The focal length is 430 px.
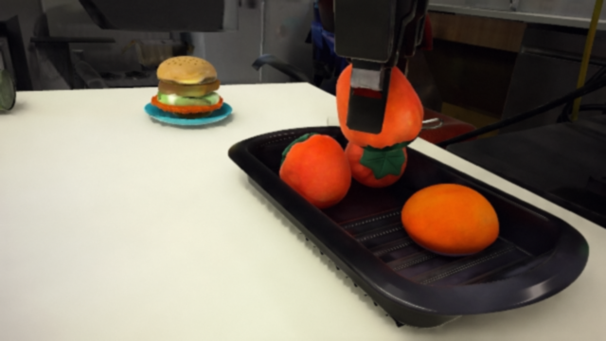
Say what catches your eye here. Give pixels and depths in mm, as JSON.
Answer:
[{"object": "orange oval fruit", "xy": [457, 216], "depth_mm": 257}, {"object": "toy hamburger", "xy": [191, 90], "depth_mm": 472}, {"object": "orange-red fruit", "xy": [407, 115], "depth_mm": 247}]

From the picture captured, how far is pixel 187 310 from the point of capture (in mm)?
218

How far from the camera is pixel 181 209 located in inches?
12.24

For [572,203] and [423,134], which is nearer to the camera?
[572,203]

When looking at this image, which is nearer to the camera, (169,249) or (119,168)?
(169,249)

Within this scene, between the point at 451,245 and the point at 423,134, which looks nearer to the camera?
the point at 451,245

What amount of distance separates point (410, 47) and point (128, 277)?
0.709ft

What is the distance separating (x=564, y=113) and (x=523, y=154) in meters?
0.22

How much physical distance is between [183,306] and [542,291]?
175mm

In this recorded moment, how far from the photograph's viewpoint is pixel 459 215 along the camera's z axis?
0.26 metres

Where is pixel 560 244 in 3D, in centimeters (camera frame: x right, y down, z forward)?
(14.4, 4.2, 24.4)

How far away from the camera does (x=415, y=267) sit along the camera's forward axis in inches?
10.40

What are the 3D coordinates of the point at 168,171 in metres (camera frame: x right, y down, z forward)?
(-0.114, 0.001, 0.368)

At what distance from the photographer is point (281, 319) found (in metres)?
0.22

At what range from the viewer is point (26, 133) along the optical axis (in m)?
0.43

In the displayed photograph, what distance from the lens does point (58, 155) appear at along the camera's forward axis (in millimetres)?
382

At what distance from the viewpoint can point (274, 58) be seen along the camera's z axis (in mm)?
1333

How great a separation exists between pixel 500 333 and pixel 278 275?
0.12 meters
